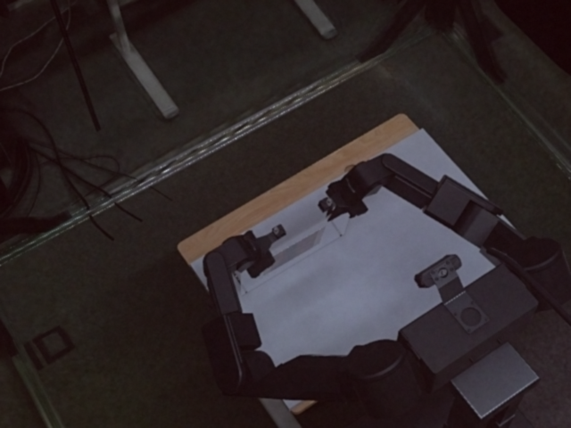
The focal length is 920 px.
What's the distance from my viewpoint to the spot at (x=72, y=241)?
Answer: 329 cm.
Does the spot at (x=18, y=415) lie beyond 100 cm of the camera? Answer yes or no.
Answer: Yes.
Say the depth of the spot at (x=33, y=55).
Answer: 373 cm.
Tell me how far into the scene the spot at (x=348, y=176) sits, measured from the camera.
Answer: 222 cm.
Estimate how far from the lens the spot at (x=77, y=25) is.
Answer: 382 cm.
